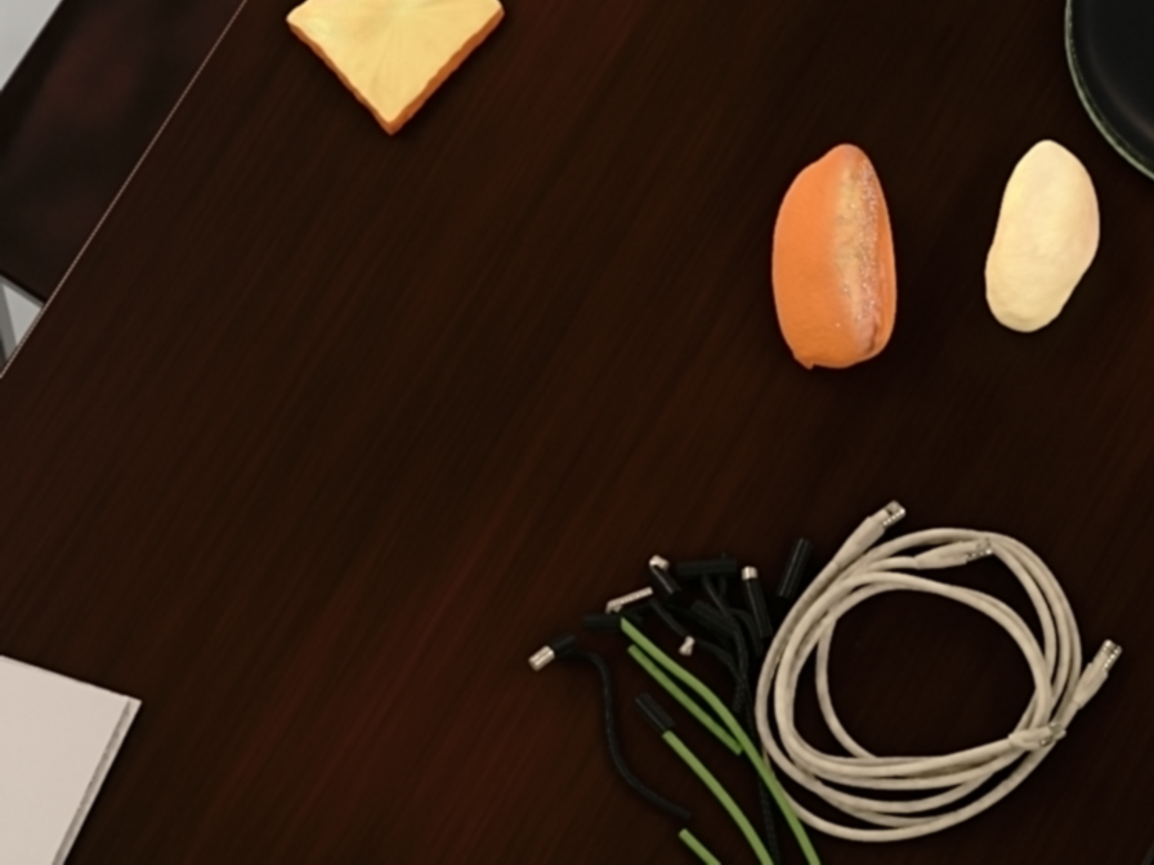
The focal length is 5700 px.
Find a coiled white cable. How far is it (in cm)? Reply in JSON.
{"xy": [1035, 724], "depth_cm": 352.8}
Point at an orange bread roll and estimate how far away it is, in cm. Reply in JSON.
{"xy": [832, 289], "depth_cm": 361.9}
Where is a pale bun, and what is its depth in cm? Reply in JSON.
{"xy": [1055, 250], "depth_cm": 362.3}
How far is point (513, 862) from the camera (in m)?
3.54
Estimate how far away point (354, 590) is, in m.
3.62
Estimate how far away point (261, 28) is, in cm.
377.3
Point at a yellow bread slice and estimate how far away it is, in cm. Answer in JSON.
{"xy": [438, 22], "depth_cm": 375.2}
